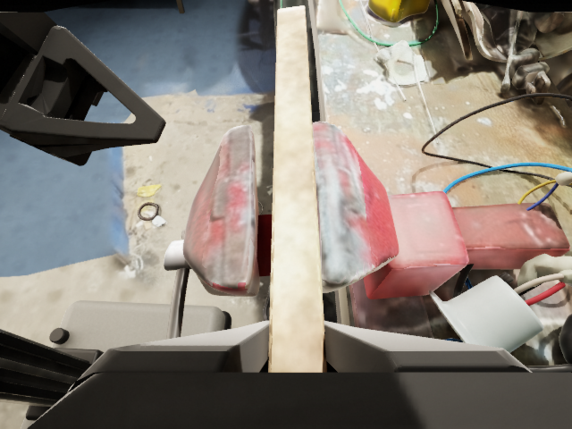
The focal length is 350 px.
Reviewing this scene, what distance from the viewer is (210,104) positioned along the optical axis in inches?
69.54

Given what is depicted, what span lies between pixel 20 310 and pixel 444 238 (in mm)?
1457

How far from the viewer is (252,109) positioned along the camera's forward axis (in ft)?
5.721

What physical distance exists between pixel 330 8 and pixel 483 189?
34.1cm

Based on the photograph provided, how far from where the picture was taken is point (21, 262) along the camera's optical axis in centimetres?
130.5

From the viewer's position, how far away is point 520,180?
33.1 cm

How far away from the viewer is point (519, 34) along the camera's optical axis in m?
0.410

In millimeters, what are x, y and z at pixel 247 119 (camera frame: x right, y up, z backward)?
(-191, 467, -1707)

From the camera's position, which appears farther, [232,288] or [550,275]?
[550,275]

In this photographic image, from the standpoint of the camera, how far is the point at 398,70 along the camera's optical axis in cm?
41.6

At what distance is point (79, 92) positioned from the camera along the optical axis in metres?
0.214

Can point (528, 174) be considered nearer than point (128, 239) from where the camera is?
Yes

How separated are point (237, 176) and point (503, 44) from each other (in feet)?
1.304

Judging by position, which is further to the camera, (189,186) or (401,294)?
(189,186)

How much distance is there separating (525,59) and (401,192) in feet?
0.742

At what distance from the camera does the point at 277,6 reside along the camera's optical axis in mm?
1302

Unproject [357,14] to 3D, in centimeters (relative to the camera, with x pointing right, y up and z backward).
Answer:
(9.9, 27.8, -48.5)

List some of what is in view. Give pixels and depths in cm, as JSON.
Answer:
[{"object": "black wire", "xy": [430, 140], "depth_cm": 29.6}, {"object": "wooden board strip", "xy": [296, 223], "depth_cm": 11.8}, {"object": "white socket", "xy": [501, 322], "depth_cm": 20.2}]
